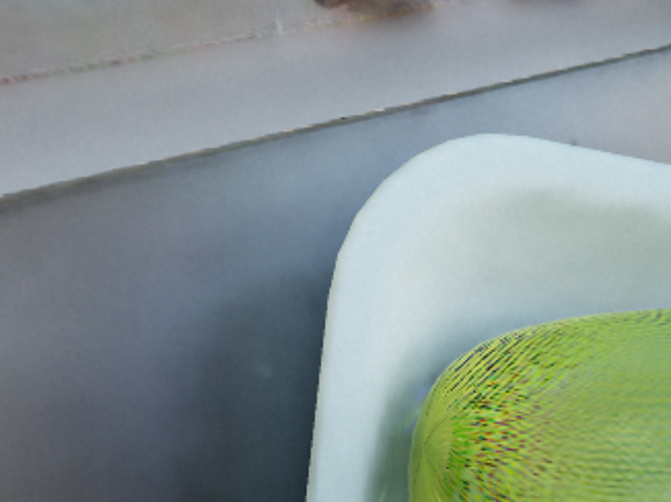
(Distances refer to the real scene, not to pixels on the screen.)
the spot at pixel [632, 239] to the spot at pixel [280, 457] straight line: 5.9 cm
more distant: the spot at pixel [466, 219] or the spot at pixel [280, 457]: the spot at pixel [280, 457]
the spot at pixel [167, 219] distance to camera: 9.9 cm
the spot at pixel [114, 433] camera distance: 9.4 cm
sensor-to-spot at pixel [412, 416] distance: 8.5 cm
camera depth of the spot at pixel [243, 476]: 9.8 cm
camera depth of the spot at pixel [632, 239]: 8.7 cm
